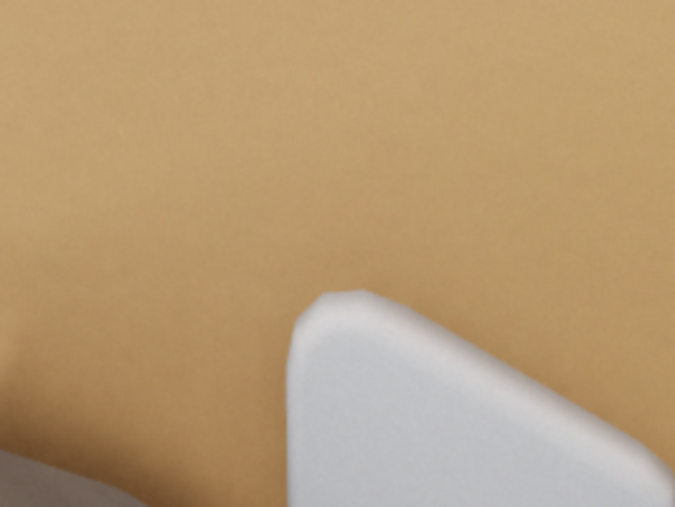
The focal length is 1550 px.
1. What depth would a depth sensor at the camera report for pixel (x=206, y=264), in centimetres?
13.4 centimetres
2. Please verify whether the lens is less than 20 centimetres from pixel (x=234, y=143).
yes
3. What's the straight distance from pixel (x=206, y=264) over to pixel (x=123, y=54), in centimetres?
2.0 centimetres
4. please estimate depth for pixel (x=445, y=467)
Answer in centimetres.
13.6 centimetres
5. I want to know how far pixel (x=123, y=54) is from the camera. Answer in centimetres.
12.5 centimetres
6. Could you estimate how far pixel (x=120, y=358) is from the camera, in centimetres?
14.0 centimetres
